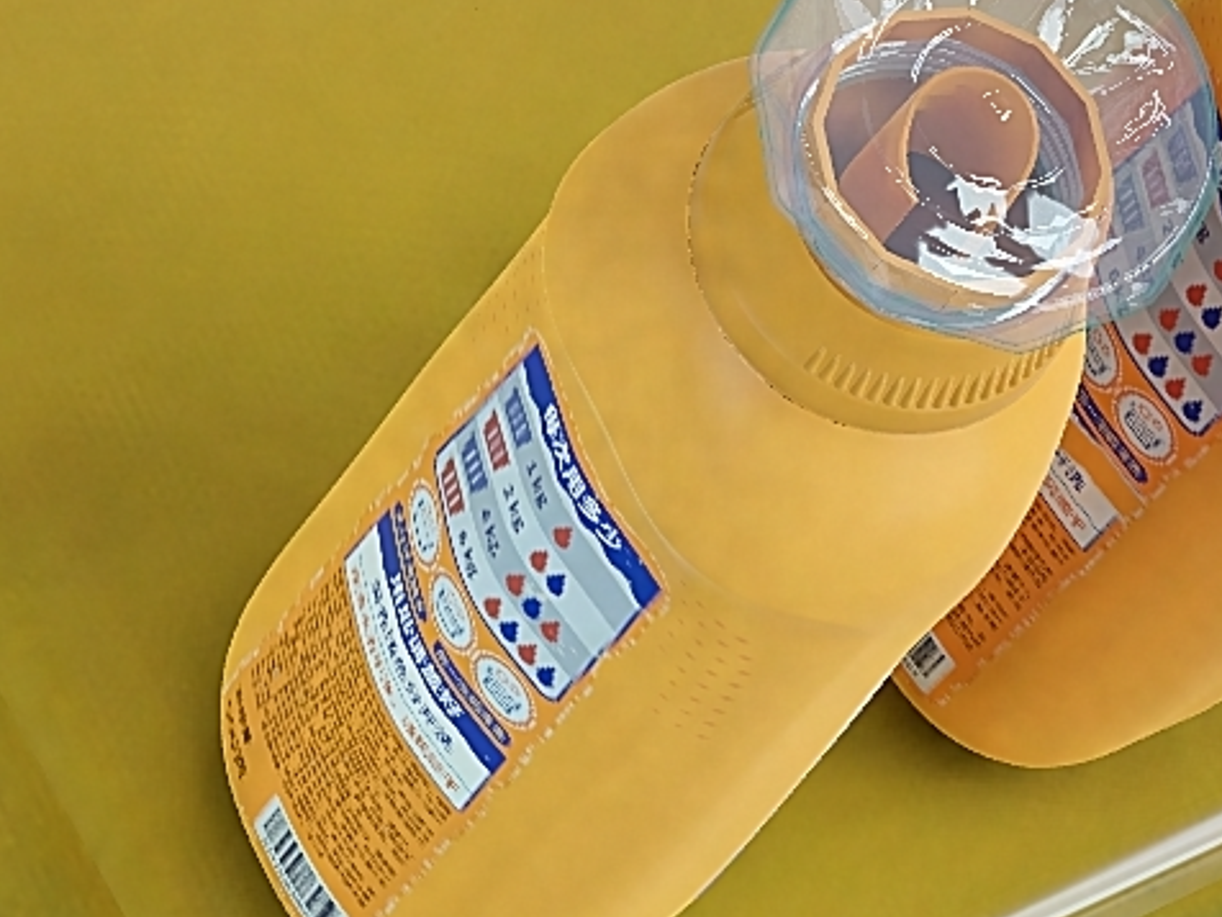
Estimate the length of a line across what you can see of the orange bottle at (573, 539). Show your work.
True size ≈ 8.6 cm
Opposite edges: (401, 398), (829, 748)
Size in pixels = √((829 − 401)² + (748 − 398)²) = 553 px
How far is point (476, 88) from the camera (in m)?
1.310
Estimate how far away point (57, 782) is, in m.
1.246
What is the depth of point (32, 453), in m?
1.263
